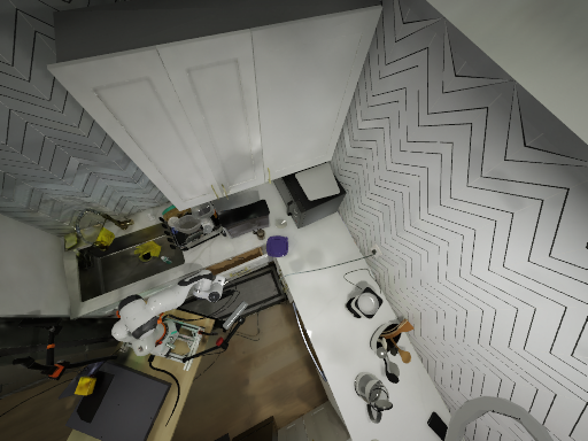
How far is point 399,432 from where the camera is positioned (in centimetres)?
140.1

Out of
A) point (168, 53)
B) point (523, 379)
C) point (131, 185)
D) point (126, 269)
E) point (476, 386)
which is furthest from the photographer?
point (126, 269)

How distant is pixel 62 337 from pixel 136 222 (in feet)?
2.79

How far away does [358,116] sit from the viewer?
1250 millimetres

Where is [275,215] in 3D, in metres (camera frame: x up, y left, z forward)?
(0.043, 0.159, 1.915)

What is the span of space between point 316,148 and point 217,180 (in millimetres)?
666

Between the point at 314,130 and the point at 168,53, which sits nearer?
the point at 168,53

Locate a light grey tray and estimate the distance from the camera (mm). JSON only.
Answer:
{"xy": [323, 186], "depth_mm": 1637}

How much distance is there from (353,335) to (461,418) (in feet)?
4.43

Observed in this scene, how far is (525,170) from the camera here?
648 mm

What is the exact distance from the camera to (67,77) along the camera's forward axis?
2.178 ft

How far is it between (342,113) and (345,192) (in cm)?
54.8

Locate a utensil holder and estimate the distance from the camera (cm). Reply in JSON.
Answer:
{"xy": [386, 334], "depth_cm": 153.8}

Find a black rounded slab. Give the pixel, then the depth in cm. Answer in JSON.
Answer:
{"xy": [439, 431], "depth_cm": 140.2}

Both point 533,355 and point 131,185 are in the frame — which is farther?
point 131,185

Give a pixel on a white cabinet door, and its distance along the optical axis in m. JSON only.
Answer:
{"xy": [206, 66], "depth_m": 0.797}

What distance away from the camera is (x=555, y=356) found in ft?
2.46

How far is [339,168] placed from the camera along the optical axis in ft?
5.46

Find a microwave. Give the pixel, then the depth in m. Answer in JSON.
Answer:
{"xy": [306, 214], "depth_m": 1.636}

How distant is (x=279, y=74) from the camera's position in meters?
0.94

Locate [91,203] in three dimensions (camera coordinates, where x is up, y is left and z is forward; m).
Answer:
(0.114, 1.387, 1.565)

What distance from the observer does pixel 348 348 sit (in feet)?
5.12
